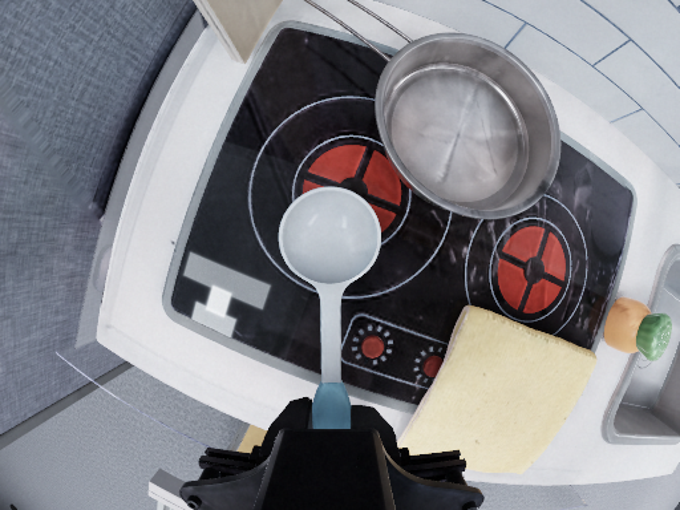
Comparing how far the surface at (144, 94) and the grey spoon at pixel (323, 254) are from the camera, the nearer is the grey spoon at pixel (323, 254).
The real-world distance between the yellow cloth at pixel (493, 375) and the orange toy at pixel (636, 328) is approximately 11 cm.
The depth of the yellow cloth at pixel (493, 375) is 15 cm.
The surface at (547, 76) sits 16 cm from the camera.
As for the surface at (319, 407) and the surface at (663, 237), the farther away is the surface at (663, 237).
